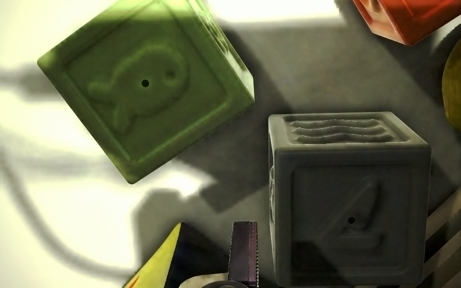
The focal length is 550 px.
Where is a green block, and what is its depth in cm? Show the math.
Position in the image: (167, 78)
Edge pixels: (104, 9), (194, 144)
Size in the image = √((194 − 104)² + (144 − 9)²) = 162 px
Physical size ≈ 5.3 cm
Depth = focal length × physical size / size in the image = 550 × 5.3 / 162 = 18.0 cm
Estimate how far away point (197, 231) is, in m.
0.257
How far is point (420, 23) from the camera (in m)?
0.176
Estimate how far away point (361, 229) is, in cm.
19.6
